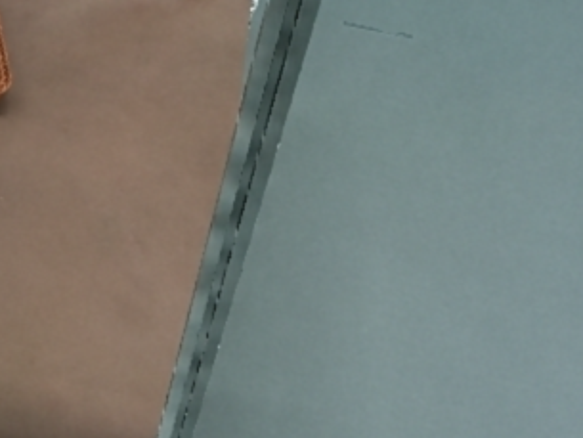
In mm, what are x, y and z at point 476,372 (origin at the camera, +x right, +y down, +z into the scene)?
(414, 344, 2693)

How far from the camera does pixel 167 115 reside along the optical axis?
1.949 metres

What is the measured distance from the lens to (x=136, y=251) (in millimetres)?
1736

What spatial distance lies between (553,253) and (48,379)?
5.765 ft

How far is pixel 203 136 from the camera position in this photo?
6.345ft

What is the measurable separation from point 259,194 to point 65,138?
0.887 meters

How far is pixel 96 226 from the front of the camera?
1.750 meters

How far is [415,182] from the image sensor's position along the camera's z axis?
306.4 centimetres

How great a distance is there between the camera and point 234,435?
243.3 cm

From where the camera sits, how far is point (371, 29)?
3.468m

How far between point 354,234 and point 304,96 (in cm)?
50.2

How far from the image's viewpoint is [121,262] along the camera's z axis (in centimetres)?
171.4

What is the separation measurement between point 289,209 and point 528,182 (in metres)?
0.688

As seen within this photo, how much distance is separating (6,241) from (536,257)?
1653 mm

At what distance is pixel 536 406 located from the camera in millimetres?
2666

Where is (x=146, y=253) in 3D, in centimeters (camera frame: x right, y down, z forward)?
(-22.2, 5.3, 173.8)

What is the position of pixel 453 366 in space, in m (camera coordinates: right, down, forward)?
(0.363, 0.332, 2.688)
